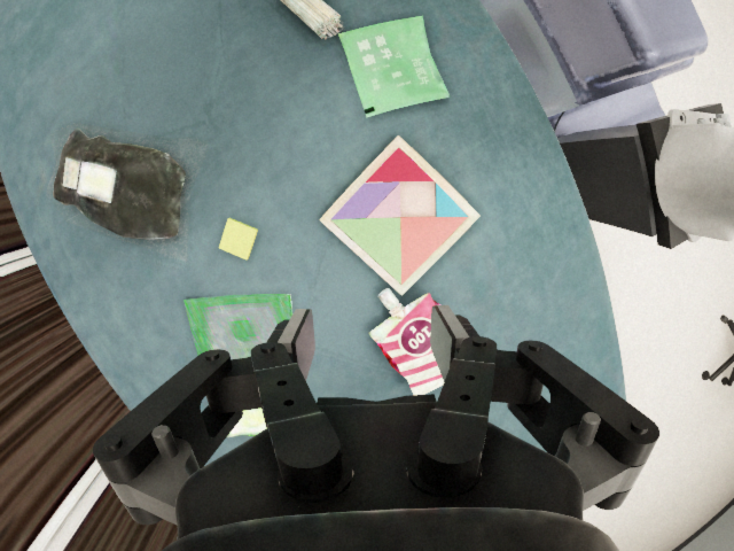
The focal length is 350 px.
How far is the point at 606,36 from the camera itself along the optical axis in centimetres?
31.1

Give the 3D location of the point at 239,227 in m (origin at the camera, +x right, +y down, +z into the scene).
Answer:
(-0.136, -0.051, 0.349)

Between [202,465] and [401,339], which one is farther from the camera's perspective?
[401,339]

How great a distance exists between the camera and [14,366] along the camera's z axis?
0.406m

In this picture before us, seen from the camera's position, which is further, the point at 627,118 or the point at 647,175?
the point at 627,118

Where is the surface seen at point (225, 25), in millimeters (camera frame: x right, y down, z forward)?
(-156, -274, 290)

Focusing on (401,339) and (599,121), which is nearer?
(401,339)

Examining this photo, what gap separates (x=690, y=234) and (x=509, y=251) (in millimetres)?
292

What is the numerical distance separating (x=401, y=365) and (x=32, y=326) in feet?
2.574

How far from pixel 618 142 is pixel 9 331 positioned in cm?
113.2

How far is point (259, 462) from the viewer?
0.205 ft

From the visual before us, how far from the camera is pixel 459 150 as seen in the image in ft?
1.098

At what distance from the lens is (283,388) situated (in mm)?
80

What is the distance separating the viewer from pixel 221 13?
285mm

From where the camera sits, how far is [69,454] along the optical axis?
0.424 meters

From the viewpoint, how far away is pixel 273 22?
292mm

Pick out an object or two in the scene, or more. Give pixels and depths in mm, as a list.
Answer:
- black bag (106,201): 312 mm
- wooden tangram board (422,206): 349 mm
- green flat sachet (387,57): 300 mm

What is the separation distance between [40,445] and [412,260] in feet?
2.380
